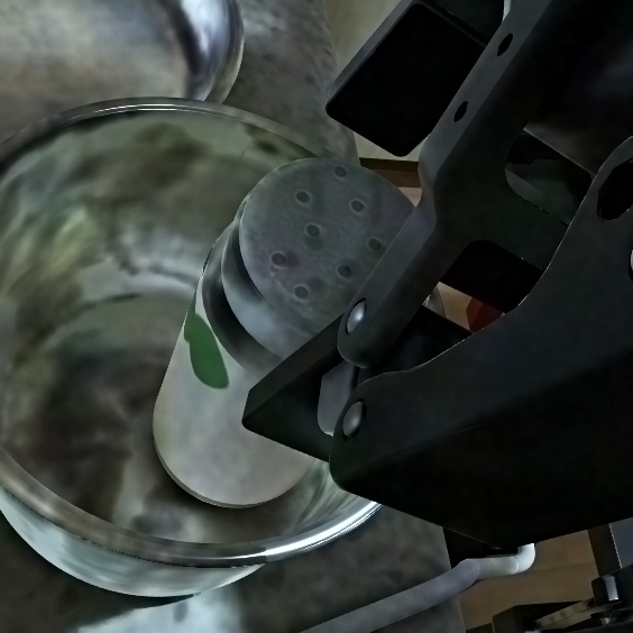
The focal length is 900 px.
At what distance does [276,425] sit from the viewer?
0.509 ft

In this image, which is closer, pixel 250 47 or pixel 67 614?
pixel 67 614

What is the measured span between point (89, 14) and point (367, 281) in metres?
0.232

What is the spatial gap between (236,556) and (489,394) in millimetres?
92

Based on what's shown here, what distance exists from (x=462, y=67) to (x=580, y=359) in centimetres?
12.2

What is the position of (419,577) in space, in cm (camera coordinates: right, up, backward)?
(3.0, -7.6, -25.6)

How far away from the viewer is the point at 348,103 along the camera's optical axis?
0.647 ft

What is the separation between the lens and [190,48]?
1.061 feet

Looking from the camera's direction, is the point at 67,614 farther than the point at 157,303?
No

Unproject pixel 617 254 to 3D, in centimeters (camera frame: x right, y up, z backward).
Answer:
(2.5, 0.5, -7.4)

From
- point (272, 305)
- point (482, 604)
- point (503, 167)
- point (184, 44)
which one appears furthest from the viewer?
point (482, 604)

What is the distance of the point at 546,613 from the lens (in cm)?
40.3

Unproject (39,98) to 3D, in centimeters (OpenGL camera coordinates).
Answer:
(-8.5, 6.7, -29.6)

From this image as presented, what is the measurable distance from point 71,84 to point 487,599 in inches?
43.32

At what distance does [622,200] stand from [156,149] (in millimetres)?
152

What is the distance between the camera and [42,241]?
22.1 cm

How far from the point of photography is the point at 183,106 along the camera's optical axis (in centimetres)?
20.9

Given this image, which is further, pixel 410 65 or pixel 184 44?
pixel 184 44

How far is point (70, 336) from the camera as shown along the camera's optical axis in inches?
10.06

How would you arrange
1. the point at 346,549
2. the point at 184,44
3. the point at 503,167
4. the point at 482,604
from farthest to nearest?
the point at 482,604
the point at 184,44
the point at 346,549
the point at 503,167

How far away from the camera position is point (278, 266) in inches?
6.53

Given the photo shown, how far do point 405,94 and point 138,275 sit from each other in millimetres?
100

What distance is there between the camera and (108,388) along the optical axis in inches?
10.08
